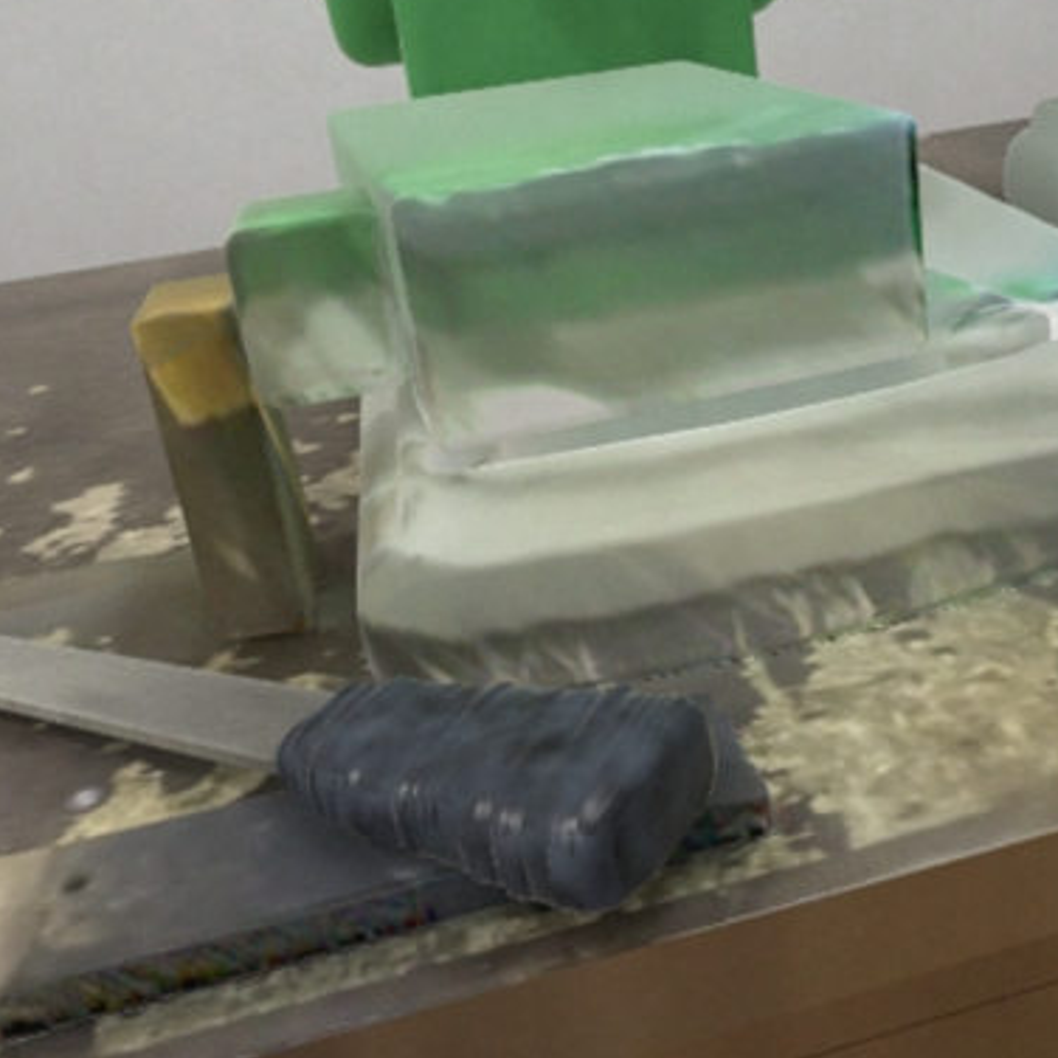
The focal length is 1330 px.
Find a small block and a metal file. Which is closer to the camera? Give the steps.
Small block: pixel (263, 555), depth: about 30.7 cm
Metal file: pixel (578, 783), depth: about 20.1 cm
Depths: 20.1 < 30.7
Closer: metal file
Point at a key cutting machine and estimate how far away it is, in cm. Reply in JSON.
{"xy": [606, 316], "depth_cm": 27.4}
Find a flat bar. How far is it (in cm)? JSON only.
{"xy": [189, 890], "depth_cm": 22.2}
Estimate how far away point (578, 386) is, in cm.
27.6
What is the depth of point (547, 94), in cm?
36.2
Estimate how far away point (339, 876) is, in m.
0.222
